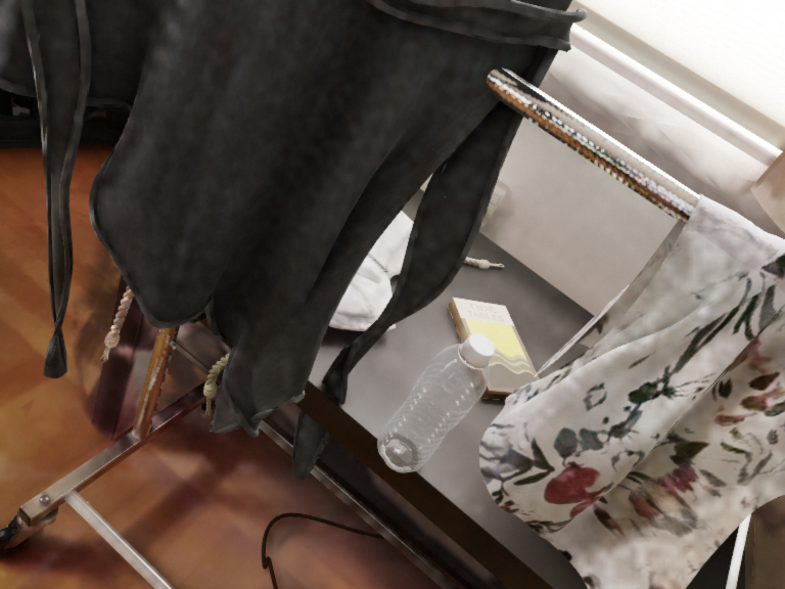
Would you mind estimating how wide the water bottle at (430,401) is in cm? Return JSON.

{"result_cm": 6}

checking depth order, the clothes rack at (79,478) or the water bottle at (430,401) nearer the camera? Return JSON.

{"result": "water bottle"}

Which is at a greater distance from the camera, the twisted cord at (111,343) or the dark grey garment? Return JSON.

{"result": "twisted cord"}

